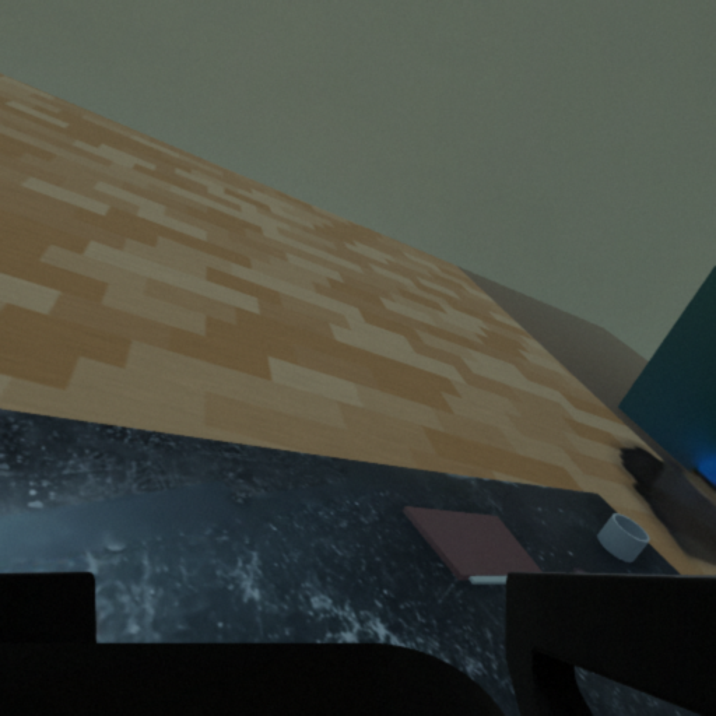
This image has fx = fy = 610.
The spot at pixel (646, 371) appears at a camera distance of 167 cm.
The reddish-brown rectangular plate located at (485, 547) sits 35 cm from the camera.
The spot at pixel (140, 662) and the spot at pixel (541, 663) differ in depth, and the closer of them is the spot at pixel (140, 662).
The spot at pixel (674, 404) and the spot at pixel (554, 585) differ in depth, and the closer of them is the spot at pixel (554, 585).
